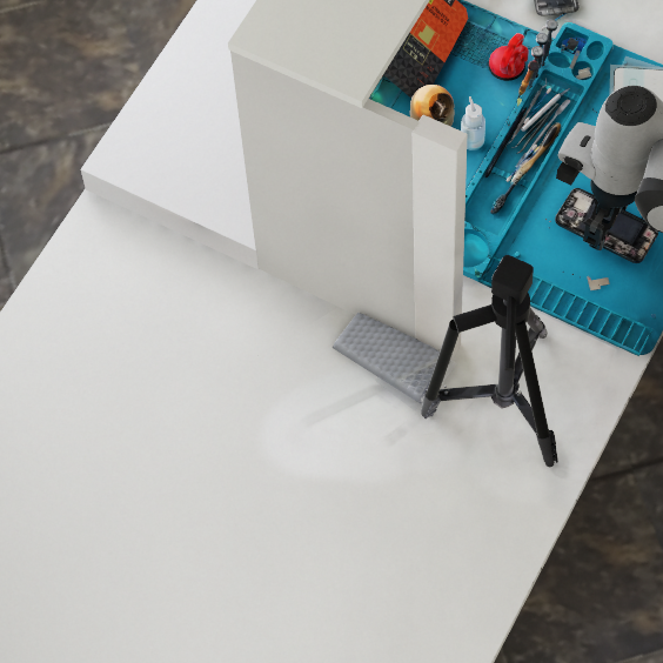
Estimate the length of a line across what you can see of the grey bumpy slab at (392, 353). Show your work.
Actual size ≈ 7.5 cm
Opposite edges: (376, 375), (406, 335)
Apparent size = sqrt((406 - 376)^2 + (375 - 335)^2) = 50 px
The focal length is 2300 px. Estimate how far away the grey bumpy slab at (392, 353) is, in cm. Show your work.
Depth = focal length * actual size / apparent size = 2300 * 7.5 / 50 = 345.0 cm
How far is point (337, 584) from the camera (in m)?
3.211
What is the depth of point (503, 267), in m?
2.997
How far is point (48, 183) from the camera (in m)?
4.479
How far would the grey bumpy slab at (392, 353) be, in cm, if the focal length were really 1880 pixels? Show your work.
Depth = focal length * actual size / apparent size = 1880 * 7.5 / 50 = 282.0 cm
